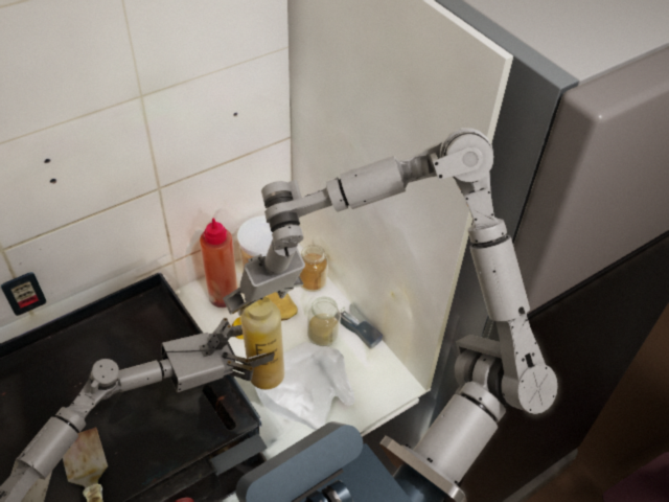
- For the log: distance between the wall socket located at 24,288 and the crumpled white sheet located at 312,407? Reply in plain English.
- The wall socket located at 24,288 and the crumpled white sheet located at 312,407 are 0.71 m apart.
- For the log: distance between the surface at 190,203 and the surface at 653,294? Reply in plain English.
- The surface at 190,203 and the surface at 653,294 are 1.17 m apart.
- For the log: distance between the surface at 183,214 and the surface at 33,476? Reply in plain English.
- The surface at 183,214 and the surface at 33,476 are 0.77 m apart.
